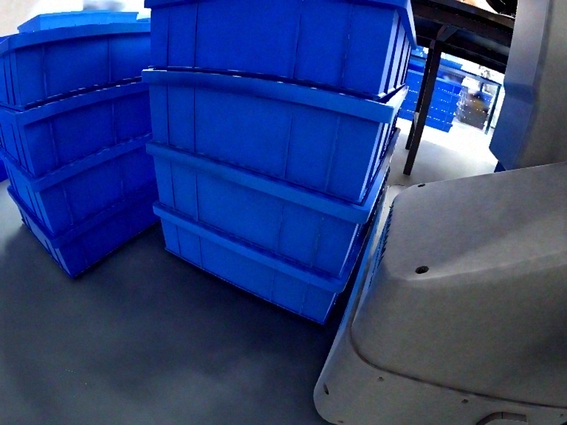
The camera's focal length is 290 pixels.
### how far apart the crate @ <308, 226> and point <234, 249>
a. 4.2 cm
b. 16.7 cm
c. 8.4 cm
b

### How far away from the viewer does the crate @ <308, 226> sit?
a. 194.4 cm
b. 96.0 cm
c. 23.4 cm
d. 47.4 cm
d

### Are the camera and point <402, 49> separated by more than 90 cm?
a. No
b. Yes
a

### Can you tell me which is farther away, point <338, 372> or point <234, 249>?
a. point <234, 249>
b. point <338, 372>
a

